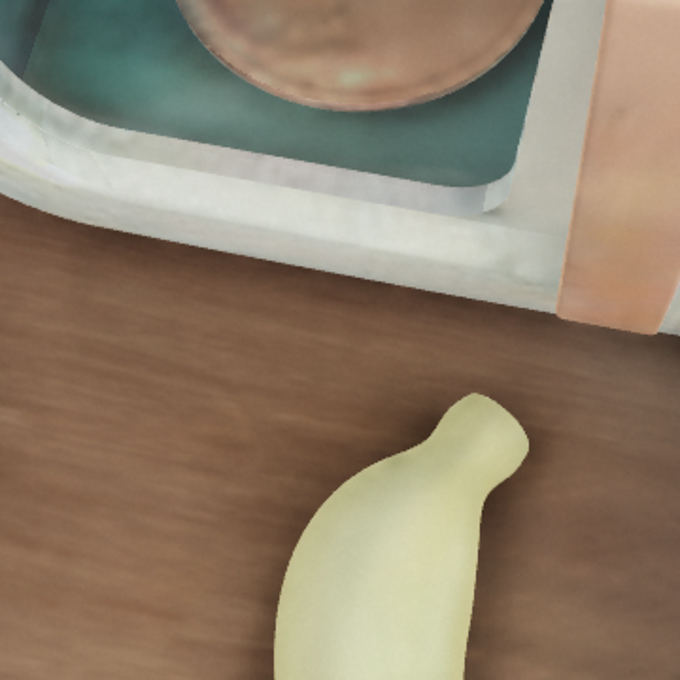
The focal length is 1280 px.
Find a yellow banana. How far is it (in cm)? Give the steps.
Position in the image: (390, 527)
Edges: (312, 517), (475, 565)
Size in the image = √((475 - 312)² + (565 - 517)²) = 170 px
Actual size ≈ 3.0 cm
Depth = focal length · actual size / size in the image = 1280 · 3.0 / 170 = 22.6 cm
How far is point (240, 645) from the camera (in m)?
0.241
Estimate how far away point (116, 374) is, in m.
0.262
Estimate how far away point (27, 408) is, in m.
0.259
